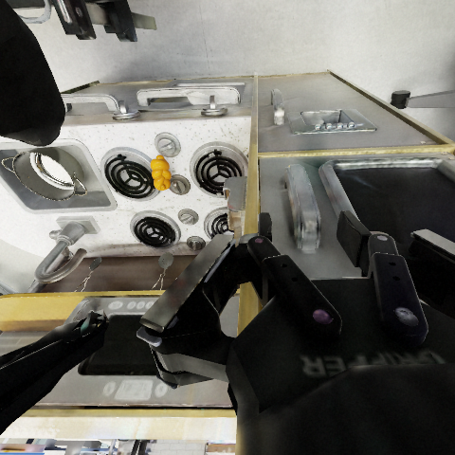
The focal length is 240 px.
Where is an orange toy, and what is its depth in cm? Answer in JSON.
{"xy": [157, 173], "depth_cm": 50.4}
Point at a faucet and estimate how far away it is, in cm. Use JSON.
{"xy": [43, 268], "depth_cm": 51.7}
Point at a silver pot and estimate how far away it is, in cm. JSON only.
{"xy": [49, 163], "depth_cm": 59.8}
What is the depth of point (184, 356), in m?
0.076
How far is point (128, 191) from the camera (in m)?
0.552
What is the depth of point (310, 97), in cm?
58.2
